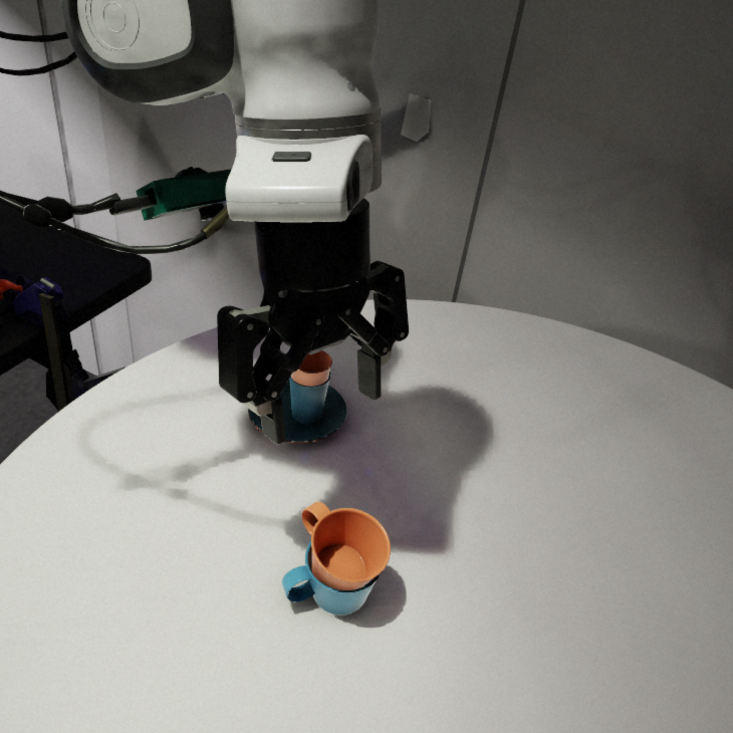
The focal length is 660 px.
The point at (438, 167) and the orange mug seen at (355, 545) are 90.3 cm apart.
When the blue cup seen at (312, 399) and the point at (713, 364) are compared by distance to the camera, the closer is the blue cup seen at (312, 399).
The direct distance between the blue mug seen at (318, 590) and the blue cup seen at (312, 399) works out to 20.0 cm.
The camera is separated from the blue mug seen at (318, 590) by 48.1 cm.
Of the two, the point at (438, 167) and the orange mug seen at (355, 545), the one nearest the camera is the orange mug seen at (355, 545).
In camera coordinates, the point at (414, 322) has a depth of 84.0 cm.
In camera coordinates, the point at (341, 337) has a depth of 46.8 cm.
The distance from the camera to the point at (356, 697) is 44.9 cm.
